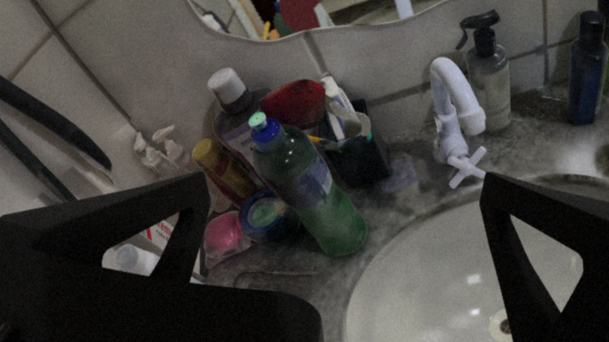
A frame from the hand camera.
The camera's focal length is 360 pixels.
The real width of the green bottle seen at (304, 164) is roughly 5.0 centimeters.
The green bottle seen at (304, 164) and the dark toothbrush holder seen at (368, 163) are 15.0 centimeters apart.
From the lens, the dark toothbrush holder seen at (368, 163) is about 44.3 centimeters away.
